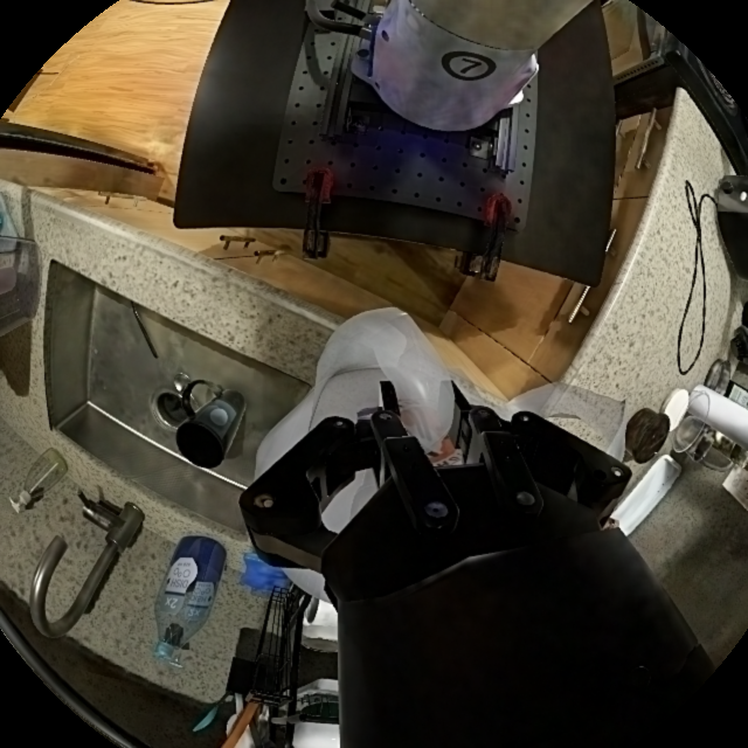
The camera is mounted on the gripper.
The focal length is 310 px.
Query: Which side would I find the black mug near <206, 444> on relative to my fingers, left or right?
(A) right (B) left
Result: (B)
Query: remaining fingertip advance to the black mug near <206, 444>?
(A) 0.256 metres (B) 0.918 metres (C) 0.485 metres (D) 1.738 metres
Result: (A)
